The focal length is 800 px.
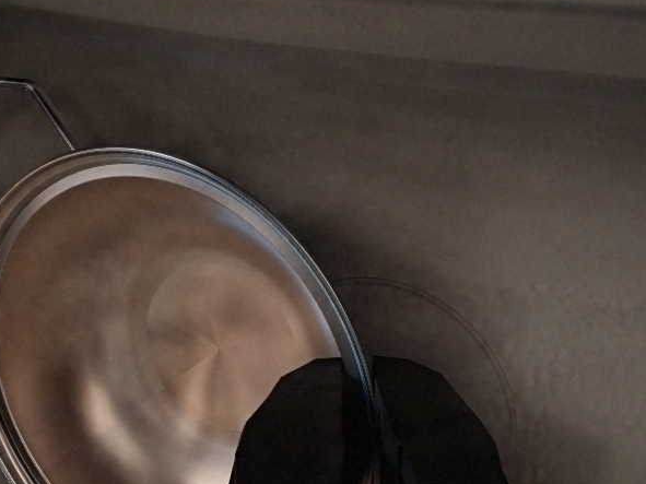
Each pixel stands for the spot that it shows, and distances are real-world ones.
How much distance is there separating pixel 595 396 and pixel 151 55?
11.2cm

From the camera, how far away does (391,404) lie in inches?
4.73

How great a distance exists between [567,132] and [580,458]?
0.062m

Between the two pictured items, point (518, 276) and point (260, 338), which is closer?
point (518, 276)

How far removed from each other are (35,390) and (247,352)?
52 millimetres

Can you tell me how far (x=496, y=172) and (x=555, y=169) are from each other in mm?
11

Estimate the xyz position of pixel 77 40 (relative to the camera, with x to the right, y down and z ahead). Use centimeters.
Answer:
(-5.4, -4.4, 17.4)

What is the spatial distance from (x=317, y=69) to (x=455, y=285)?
49 millimetres

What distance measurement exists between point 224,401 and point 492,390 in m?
0.062

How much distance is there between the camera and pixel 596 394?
5.81 inches

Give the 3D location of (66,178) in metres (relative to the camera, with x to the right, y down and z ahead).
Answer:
(-0.050, -0.012, 0.156)

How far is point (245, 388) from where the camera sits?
0.586ft

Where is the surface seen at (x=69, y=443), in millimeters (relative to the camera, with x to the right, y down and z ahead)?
(-59, 47, 187)

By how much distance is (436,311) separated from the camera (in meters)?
0.158

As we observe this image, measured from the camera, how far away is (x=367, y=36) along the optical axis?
4.31 inches

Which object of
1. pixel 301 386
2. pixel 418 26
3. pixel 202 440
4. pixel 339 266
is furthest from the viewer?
pixel 202 440

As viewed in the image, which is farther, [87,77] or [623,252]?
[87,77]

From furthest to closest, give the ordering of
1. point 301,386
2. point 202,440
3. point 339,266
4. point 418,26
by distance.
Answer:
point 202,440 > point 339,266 > point 301,386 > point 418,26

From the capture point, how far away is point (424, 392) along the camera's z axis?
12.7 cm

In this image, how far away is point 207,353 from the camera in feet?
0.594

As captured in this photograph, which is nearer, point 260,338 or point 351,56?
point 351,56

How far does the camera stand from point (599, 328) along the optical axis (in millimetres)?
145

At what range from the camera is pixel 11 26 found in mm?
176
